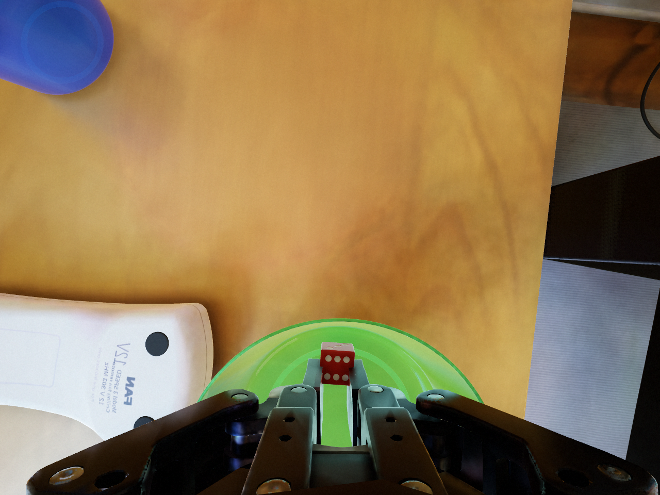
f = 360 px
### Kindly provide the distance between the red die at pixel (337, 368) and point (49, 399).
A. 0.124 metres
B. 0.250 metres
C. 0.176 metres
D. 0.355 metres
A. 0.124 metres

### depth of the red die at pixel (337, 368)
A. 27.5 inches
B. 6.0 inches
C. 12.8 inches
B. 6.0 inches

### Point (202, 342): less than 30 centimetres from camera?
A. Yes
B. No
A. Yes

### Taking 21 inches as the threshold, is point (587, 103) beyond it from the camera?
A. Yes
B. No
A. Yes

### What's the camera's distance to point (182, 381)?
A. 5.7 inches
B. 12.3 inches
A. 5.7 inches

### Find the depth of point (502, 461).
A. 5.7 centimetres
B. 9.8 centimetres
B. 9.8 centimetres

